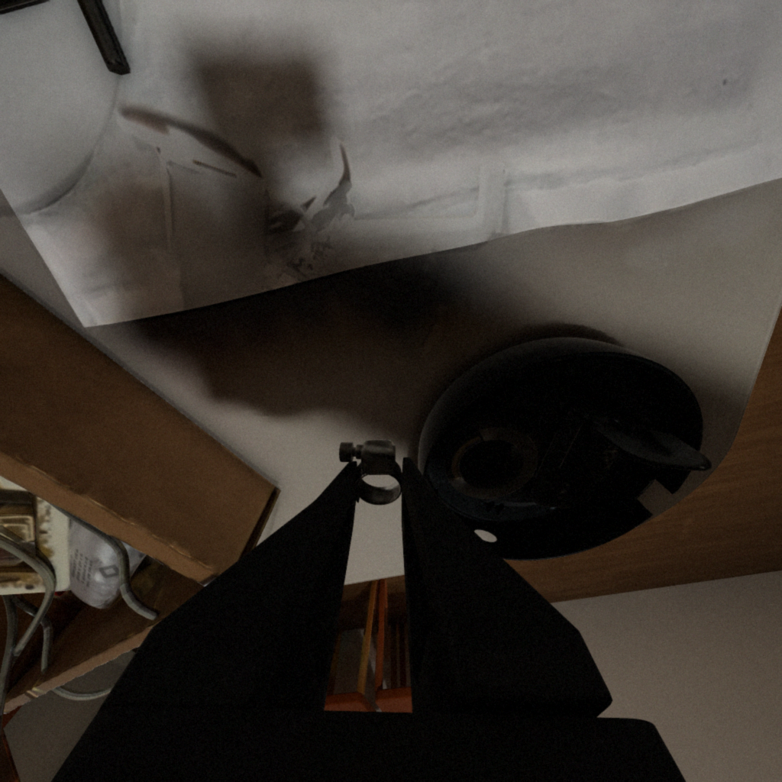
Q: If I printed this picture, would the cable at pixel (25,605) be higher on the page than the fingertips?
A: No.
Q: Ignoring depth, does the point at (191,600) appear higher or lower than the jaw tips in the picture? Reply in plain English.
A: The point at (191,600) is lower in the picture.
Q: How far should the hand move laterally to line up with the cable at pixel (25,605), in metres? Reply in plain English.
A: In the left-right direction, the cable at pixel (25,605) is displaced from the claw by 0.269 metres left.
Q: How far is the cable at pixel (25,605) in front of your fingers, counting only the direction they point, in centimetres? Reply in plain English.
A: Moving straight along its axis, the tool tip reaches the level of the cable at pixel (25,605) after 1.6 centimetres.
